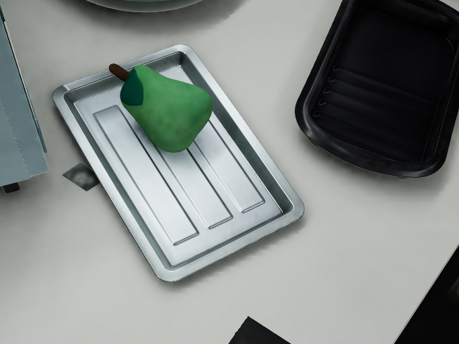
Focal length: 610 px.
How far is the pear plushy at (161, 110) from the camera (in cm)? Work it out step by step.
Physical span ≈ 8.1 cm
Edges: (119, 94), (203, 127)
Span in pixels = sqrt((203 - 119)^2 + (127 - 94)^2) = 90 px
Distance = focal length * physical span / span in pixels = 610 * 8.1 / 90 = 54.9 cm
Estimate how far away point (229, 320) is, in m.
0.512
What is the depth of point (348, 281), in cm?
54.5
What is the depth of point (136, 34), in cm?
63.8
